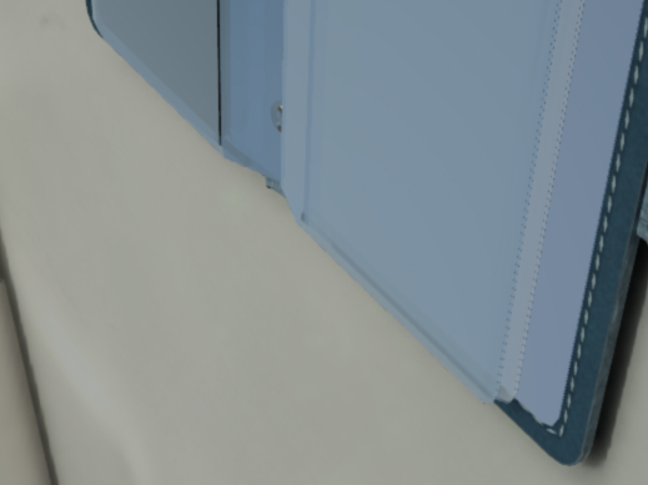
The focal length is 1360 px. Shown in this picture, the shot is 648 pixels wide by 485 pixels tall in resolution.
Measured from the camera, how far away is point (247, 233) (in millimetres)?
269

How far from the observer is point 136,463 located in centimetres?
37.8

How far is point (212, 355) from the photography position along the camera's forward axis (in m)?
0.304

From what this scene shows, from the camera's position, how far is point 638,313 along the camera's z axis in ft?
0.572

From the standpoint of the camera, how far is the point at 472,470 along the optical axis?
221 mm

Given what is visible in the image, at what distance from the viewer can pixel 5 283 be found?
43.9 centimetres

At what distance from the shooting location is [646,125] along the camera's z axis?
15.8 cm

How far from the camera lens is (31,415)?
0.455 metres

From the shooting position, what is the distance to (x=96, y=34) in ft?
1.002

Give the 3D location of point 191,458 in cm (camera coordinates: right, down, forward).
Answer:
(-3.3, 5.4, 33.7)
